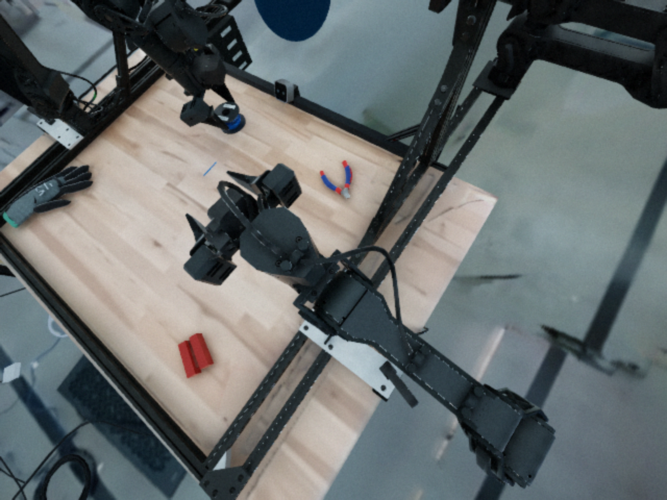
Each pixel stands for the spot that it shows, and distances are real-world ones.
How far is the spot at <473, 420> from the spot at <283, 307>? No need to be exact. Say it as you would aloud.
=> Thirty-five centimetres.
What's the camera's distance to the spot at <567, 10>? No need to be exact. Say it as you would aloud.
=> Forty-one centimetres.
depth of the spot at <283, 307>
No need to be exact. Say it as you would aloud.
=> Forty-eight centimetres.
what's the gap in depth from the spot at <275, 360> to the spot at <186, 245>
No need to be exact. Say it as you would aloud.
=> Ten centimetres.
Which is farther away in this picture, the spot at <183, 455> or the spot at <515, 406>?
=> The spot at <183, 455>.
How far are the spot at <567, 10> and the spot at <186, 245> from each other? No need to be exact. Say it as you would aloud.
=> Eighty-four centimetres.
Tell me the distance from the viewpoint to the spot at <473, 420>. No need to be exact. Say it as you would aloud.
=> Twenty-three centimetres.
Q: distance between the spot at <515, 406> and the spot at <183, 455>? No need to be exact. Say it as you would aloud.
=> Fifty centimetres.
